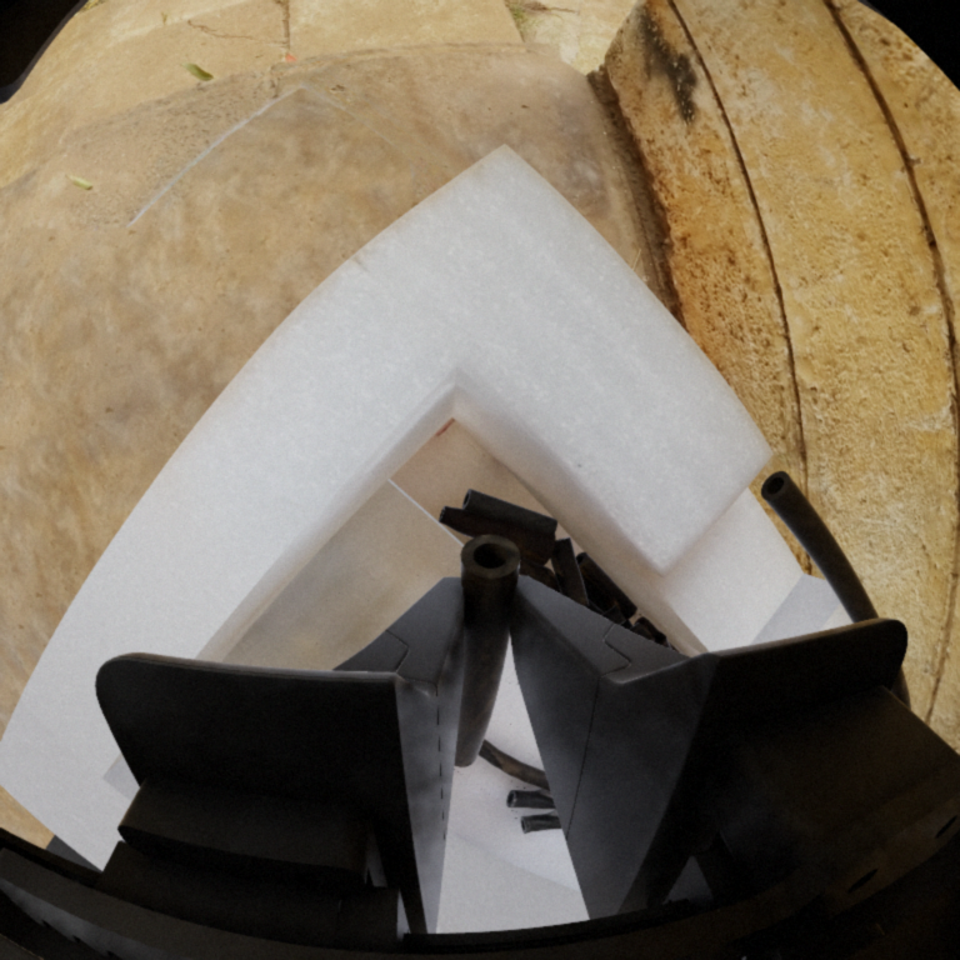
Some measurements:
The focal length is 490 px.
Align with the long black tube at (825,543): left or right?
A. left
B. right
B
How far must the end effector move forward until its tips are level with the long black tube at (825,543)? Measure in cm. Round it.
2 centimetres
